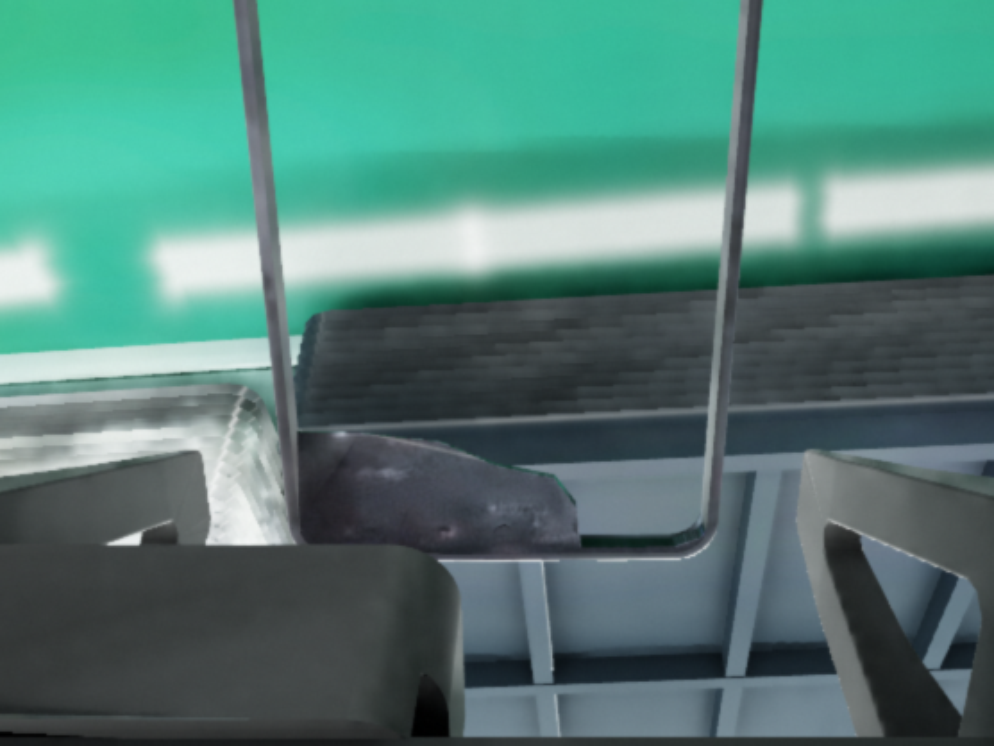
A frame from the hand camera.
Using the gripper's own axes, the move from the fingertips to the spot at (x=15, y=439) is 23.7 cm to the left, 11.9 cm down and 27.0 cm forward.
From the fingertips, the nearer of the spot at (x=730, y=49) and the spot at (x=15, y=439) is the spot at (x=730, y=49).
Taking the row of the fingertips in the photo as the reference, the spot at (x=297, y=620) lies below it.
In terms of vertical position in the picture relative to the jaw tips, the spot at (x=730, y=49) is further up.
